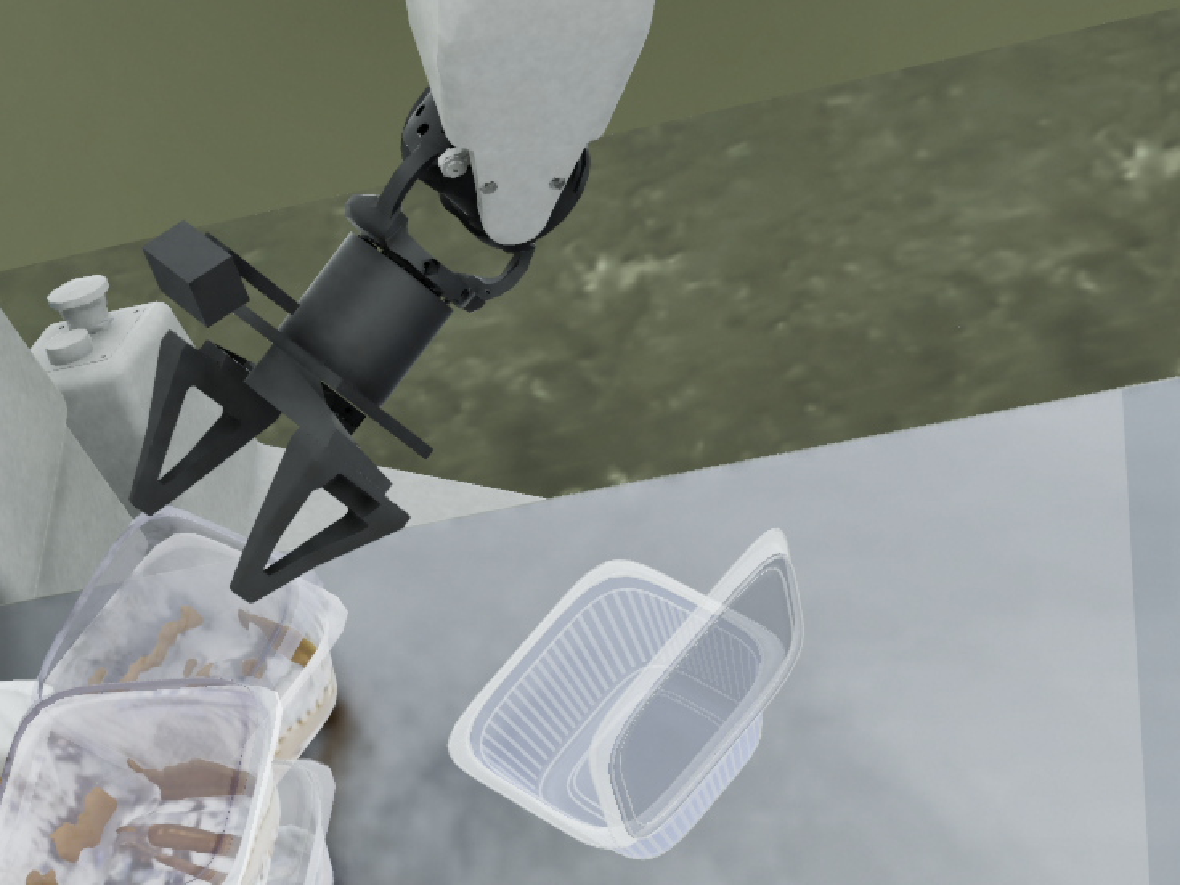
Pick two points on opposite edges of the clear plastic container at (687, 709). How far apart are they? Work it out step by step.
Physical size ≈ 10.9 cm
Edge pixels: (562, 598), (749, 759)
Apparent size = √((749 - 562)² + (759 - 598)²) = 247 px
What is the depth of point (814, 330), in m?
2.77
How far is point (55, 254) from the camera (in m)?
3.19
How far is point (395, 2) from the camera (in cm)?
321.2
